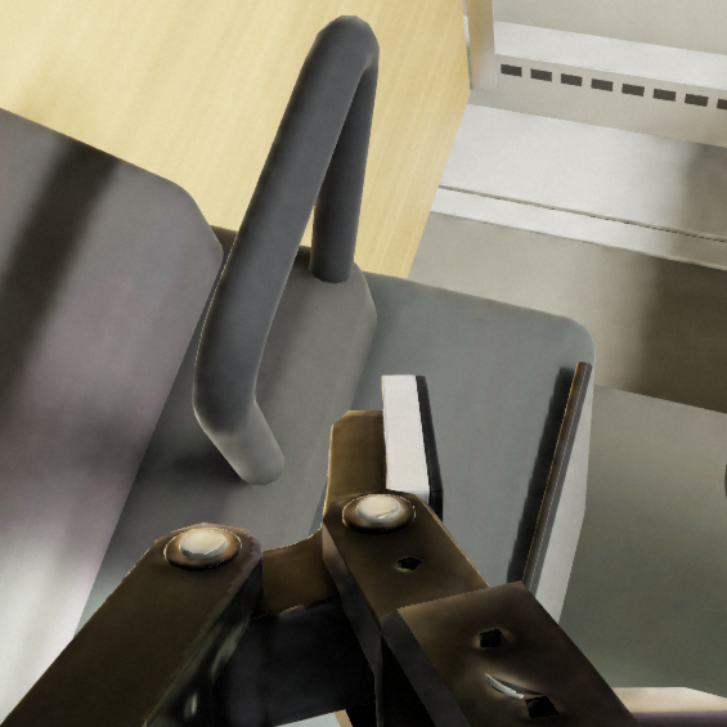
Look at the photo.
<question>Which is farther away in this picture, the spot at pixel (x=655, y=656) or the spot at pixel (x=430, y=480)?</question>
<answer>Checking the spot at pixel (x=655, y=656) against the spot at pixel (x=430, y=480), the farther from the camera turns out to be the spot at pixel (x=655, y=656).</answer>
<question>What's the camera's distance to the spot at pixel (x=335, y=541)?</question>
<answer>Along the camera's viewing axis, the spot at pixel (x=335, y=541) is 0.117 m out.</answer>
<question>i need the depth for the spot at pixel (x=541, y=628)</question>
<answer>Measured from the camera, the spot at pixel (x=541, y=628) is 0.095 m away.</answer>
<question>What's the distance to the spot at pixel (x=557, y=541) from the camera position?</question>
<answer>The distance from the camera to the spot at pixel (x=557, y=541) comes out to 0.402 m.</answer>
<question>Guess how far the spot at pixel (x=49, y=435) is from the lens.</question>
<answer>The camera sees the spot at pixel (x=49, y=435) at a depth of 0.301 m.</answer>
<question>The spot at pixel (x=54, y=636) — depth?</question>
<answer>Looking through the camera, the spot at pixel (x=54, y=636) is about 0.307 m away.</answer>
